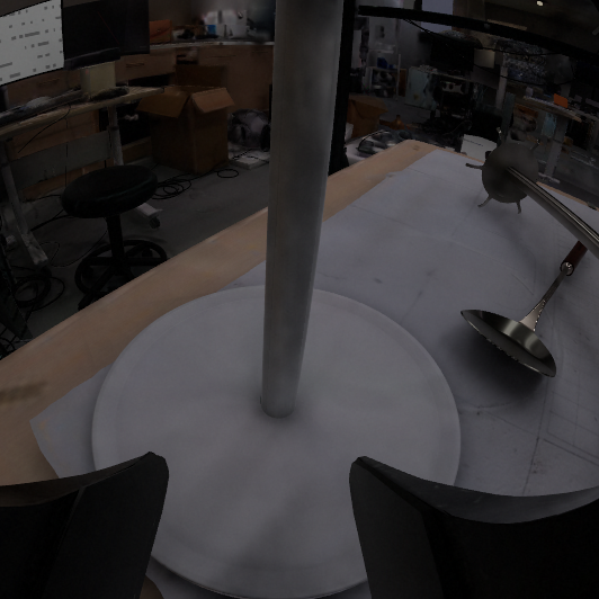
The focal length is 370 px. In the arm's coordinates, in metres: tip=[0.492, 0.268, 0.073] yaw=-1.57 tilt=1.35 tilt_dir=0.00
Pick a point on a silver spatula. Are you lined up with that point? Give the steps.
Silver spatula: at (501, 334)
Going straight down, the gripper lands at: (257, 511)
Offset right in the image ≈ 0.184 m
Offset up in the image ≈ 0.117 m
Image right, in the arm's axes = (cos(yaw), sin(yaw)) = (cos(-1.57), sin(-1.57)) = (0.001, -1.000)
Image up, in the arm's axes = (-sin(yaw), cos(yaw)) = (1.000, 0.001)
Move = offset right × image right + offset up × image up = 0.184 × (0.001, -1.000) + 0.117 × (1.000, 0.001) = (0.117, -0.184) m
Goal = tip + move = (0.492, 0.268) + (0.117, -0.184) = (0.609, 0.084) m
Distance to move = √(0.117² + (-0.184)²) = 0.218 m
Lined up (within 0.02 m)? 0.218 ≥ 0.02, so no
